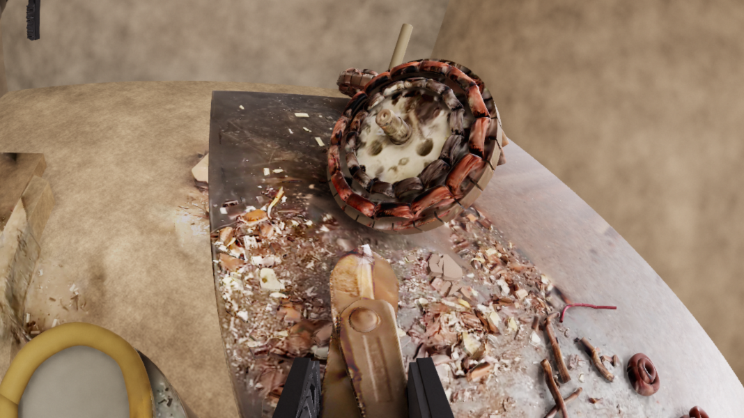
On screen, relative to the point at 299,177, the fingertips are lower.
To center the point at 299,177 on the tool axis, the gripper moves 6 centimeters left and 7 centimeters up.
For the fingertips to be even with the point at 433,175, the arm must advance 10 centimeters.
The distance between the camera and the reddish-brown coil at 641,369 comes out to 16 centimeters.
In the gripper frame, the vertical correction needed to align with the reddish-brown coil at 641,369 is 8 centimeters down.
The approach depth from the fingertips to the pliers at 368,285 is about 5 centimeters.
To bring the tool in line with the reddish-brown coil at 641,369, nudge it right.
